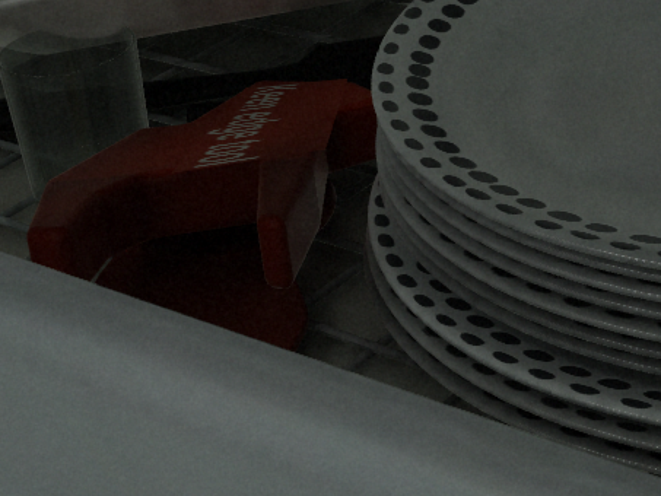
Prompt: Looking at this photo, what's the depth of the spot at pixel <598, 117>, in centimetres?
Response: 49.4

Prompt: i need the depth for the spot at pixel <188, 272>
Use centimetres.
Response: 54.2

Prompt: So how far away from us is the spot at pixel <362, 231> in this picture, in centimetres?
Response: 57.5

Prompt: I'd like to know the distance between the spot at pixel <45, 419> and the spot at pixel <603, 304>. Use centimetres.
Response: 16.8

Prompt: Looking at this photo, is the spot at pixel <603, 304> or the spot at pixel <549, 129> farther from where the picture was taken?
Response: spot at pixel <549, 129>

